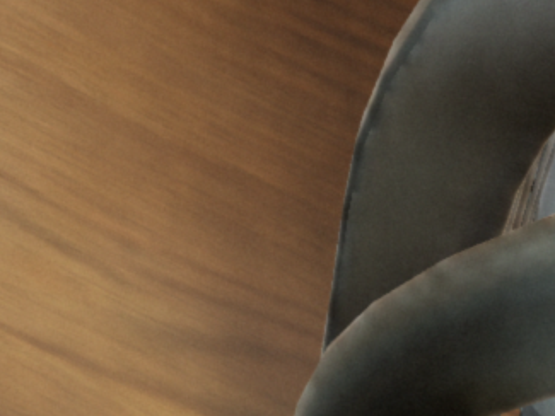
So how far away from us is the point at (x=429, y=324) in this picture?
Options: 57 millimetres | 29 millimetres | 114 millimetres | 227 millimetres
114 millimetres
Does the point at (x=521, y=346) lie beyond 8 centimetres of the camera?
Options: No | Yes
Yes
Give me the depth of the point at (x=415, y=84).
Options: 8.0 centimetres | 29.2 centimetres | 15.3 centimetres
15.3 centimetres
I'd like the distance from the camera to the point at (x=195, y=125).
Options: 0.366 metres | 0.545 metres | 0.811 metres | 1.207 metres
0.545 metres
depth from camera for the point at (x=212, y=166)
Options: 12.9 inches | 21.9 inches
21.9 inches
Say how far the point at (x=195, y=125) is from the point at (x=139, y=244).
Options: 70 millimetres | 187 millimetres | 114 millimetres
70 millimetres
